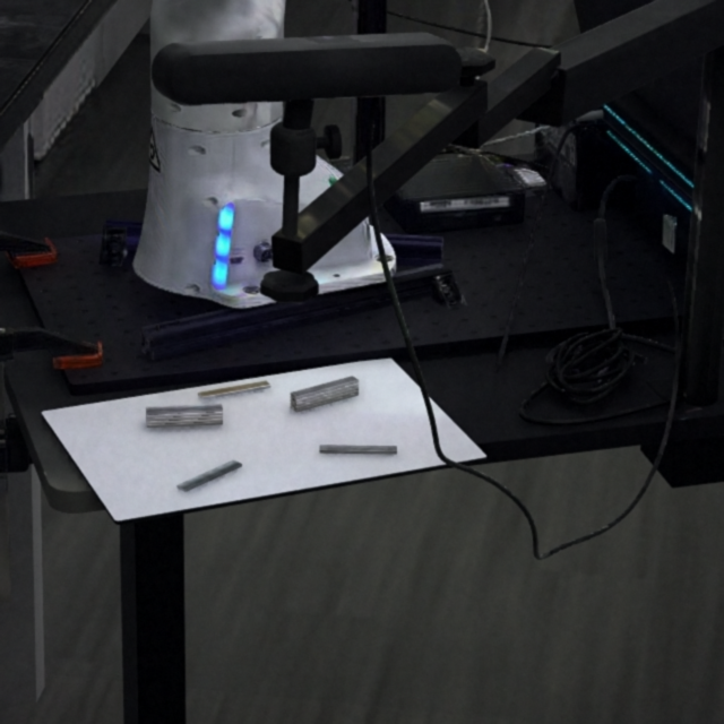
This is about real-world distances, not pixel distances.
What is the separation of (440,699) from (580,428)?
5.219 ft

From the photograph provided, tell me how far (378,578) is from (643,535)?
1.375 feet

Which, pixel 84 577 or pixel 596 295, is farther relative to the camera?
pixel 84 577

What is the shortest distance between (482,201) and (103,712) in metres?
1.392

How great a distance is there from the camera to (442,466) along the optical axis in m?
2.154

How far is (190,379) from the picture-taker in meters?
2.285

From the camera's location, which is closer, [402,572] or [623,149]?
[623,149]

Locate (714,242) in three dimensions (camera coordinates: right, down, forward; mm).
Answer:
(275, -93, 2203)

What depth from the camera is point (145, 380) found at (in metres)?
2.274

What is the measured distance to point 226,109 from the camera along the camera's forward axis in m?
2.291

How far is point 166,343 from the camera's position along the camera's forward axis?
2.302 m

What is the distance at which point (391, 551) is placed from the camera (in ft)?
13.556

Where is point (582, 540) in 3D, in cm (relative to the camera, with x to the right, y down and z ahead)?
(16.2, 13.1, 207.1)

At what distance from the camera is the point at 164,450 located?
7.108ft

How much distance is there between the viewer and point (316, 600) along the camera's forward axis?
3.998 metres

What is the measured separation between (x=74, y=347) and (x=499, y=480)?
6.932ft

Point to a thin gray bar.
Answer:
(201,480)

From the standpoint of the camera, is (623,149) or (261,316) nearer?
(261,316)
